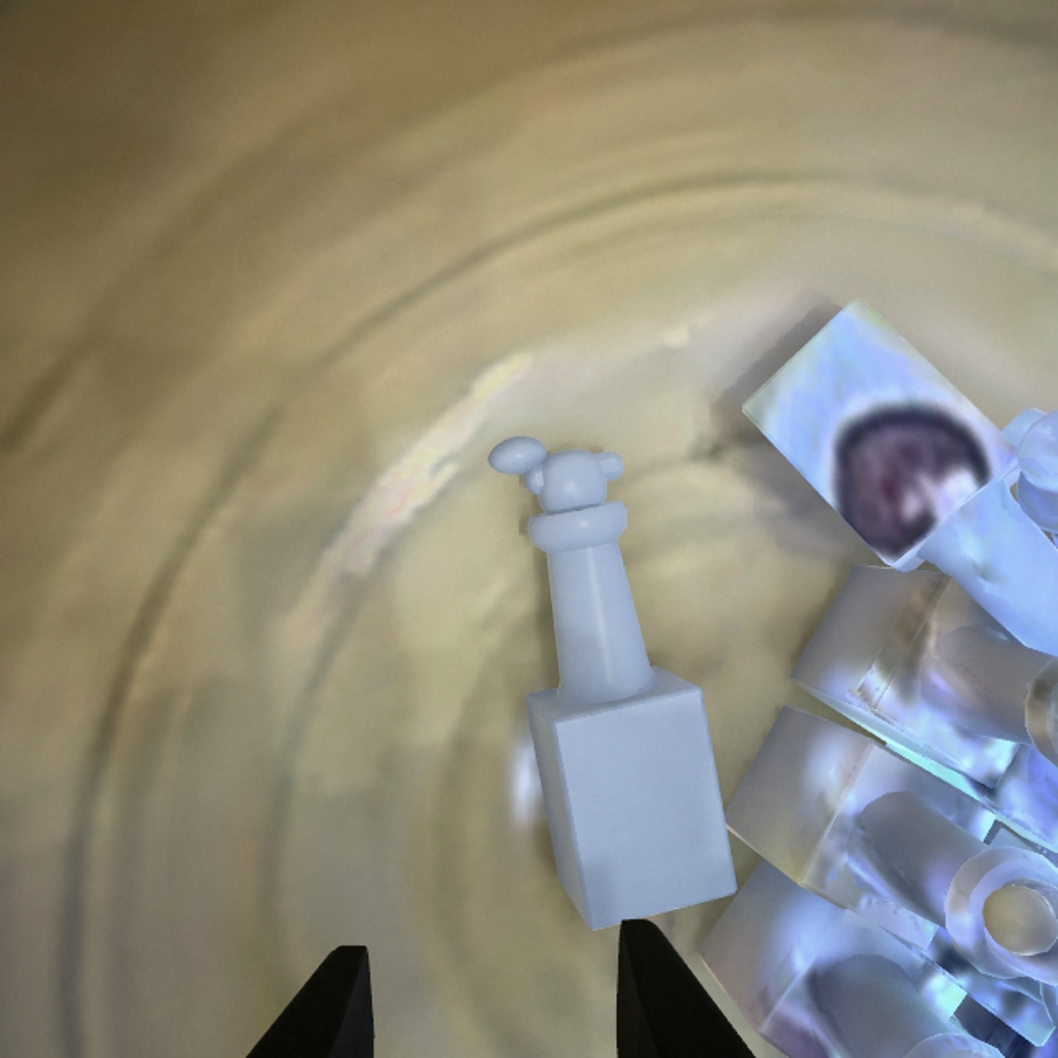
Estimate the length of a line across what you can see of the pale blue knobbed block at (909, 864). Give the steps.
Real size ≈ 2.3 cm
Edge pixels: (877, 923), (952, 785)
Apparent size = √((952 - 877)² + (923 - 785)²) = 157 px
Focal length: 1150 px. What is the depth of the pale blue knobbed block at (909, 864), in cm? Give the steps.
Distance from the camera = focal length × real size / apparent size = 1150 × 2.3 / 157 = 16.8 cm
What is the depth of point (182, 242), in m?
0.130
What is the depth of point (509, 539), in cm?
18.8
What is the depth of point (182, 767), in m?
0.163
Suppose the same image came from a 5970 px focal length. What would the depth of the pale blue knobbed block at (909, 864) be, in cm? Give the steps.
Distance from the camera = focal length × real size / apparent size = 5970 × 2.3 / 157 = 87.5 cm
